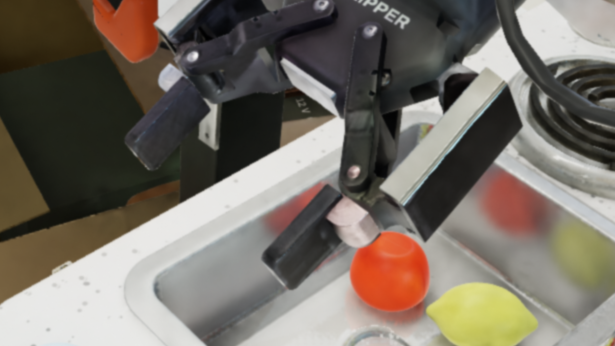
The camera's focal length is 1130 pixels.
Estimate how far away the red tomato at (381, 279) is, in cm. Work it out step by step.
Real size ≈ 4.7 cm
Opposite edges: (358, 296), (423, 251)
Apparent size = √((423 - 358)² + (296 - 251)²) = 79 px
Distance from the camera = focal length · real size / apparent size = 1130 · 4.7 / 79 = 67.2 cm
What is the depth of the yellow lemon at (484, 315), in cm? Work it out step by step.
Real size ≈ 4.3 cm
Opposite edges: (451, 341), (512, 294)
Apparent size = √((512 - 451)² + (341 - 294)²) = 77 px
Distance from the camera = focal length · real size / apparent size = 1130 · 4.3 / 77 = 63.1 cm
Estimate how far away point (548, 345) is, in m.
0.65
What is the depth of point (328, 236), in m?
0.41
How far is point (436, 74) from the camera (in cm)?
41.4
